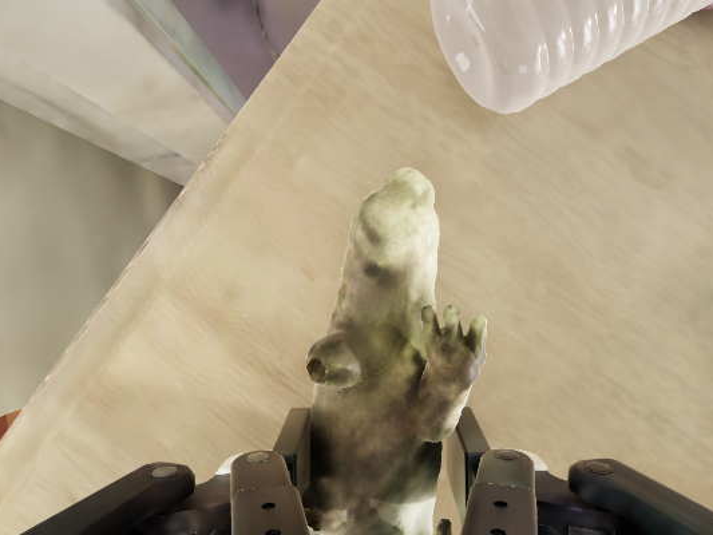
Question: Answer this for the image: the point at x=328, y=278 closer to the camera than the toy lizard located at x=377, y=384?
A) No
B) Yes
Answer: A)

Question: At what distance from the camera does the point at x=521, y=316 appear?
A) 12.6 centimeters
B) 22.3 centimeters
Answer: B)

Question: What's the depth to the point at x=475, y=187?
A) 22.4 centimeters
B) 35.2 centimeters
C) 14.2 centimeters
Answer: A)

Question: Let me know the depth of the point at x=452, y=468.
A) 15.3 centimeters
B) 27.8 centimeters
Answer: A)

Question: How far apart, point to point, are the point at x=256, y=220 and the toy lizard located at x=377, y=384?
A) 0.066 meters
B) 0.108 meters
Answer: B)

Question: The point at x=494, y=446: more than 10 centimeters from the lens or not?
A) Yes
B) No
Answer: A)

